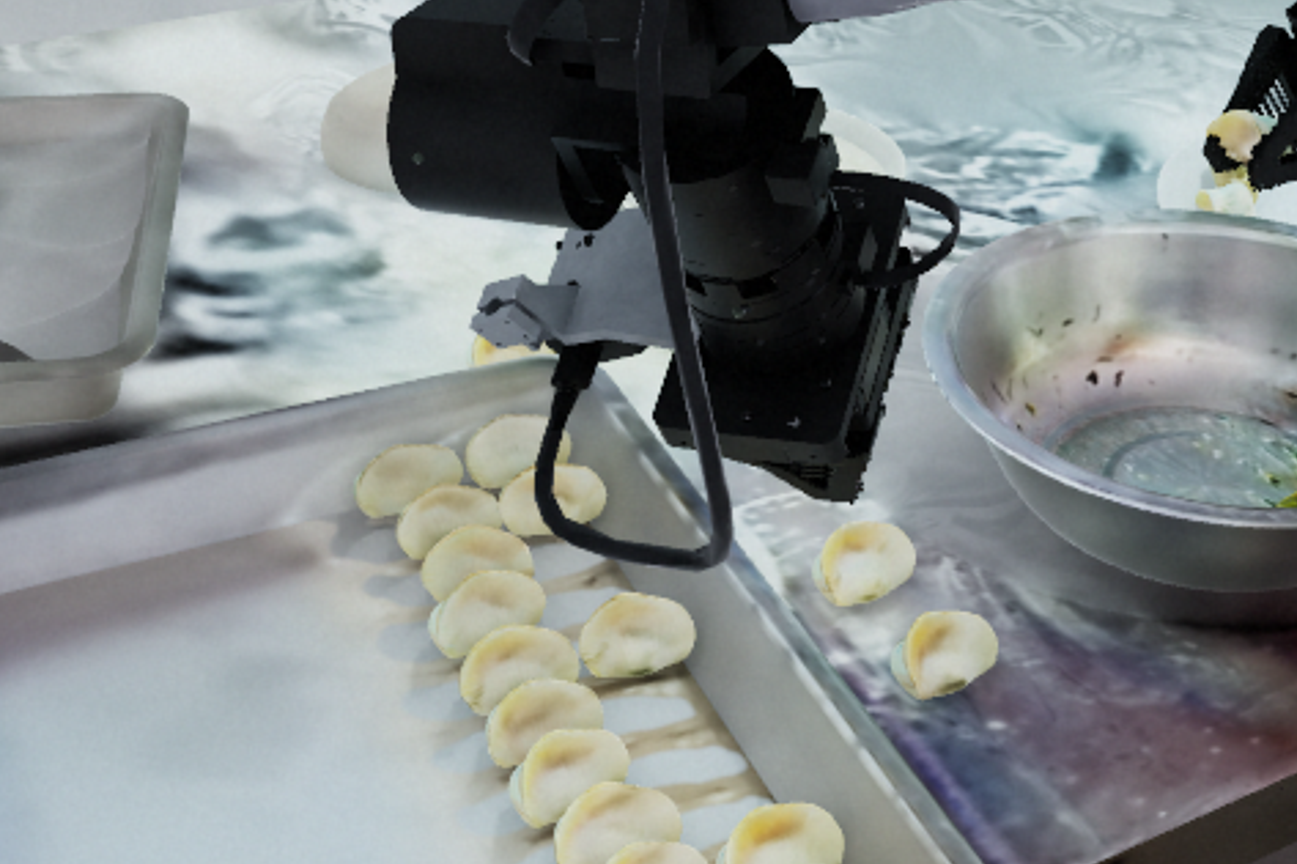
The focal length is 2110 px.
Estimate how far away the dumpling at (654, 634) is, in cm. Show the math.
Real size ≈ 5.0 cm
Endpoints: (581, 634), (695, 634)
Apparent size = 695 - 581 = 114 px
Distance from the camera = focal length × real size / apparent size = 2110 × 5.0 / 114 = 92.5 cm
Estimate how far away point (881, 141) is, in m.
1.30
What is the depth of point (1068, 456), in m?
1.08
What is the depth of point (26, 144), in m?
1.27
